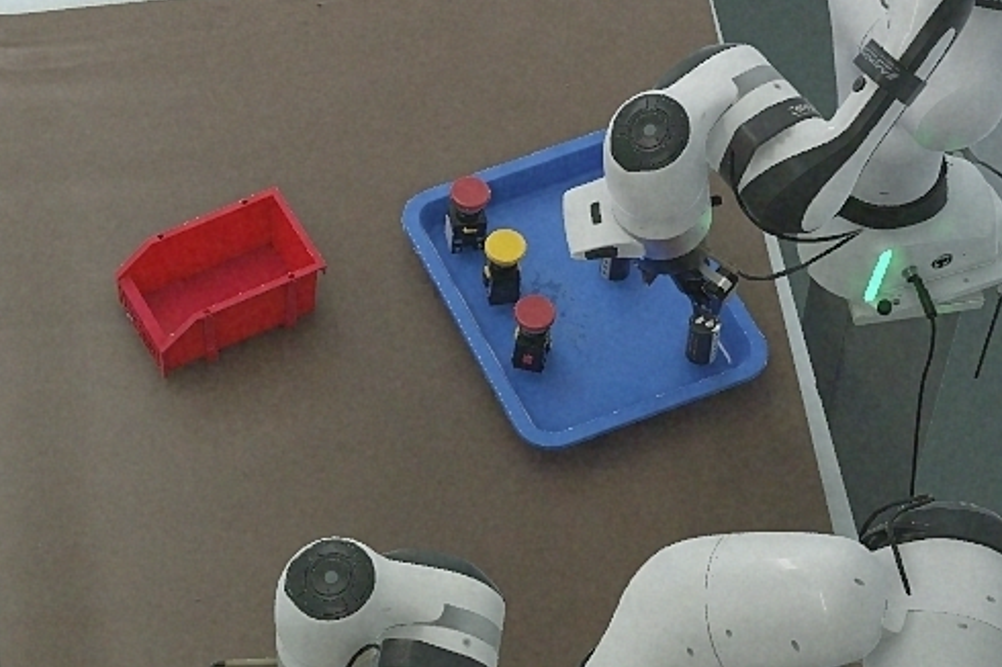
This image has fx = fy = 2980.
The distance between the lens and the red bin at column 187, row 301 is 2.96m.
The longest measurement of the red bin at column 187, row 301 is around 0.20m.
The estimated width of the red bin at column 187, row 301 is 0.13m.
